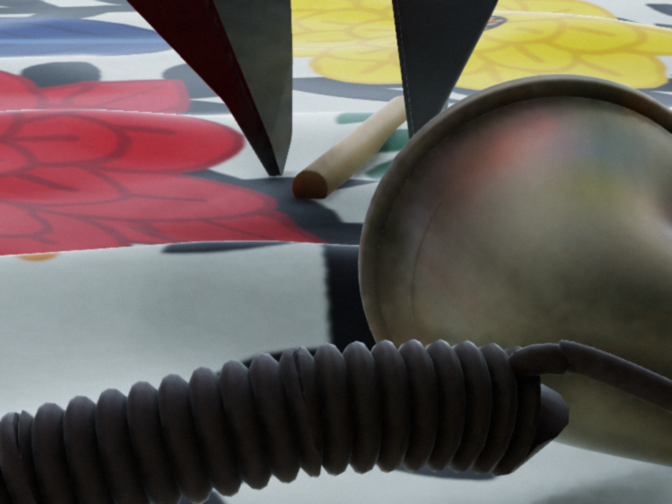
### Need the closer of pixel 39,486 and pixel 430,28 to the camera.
pixel 39,486

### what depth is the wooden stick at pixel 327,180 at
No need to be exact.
around 51 cm

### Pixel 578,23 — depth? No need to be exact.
around 70 cm

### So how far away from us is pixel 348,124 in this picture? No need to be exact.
around 57 cm

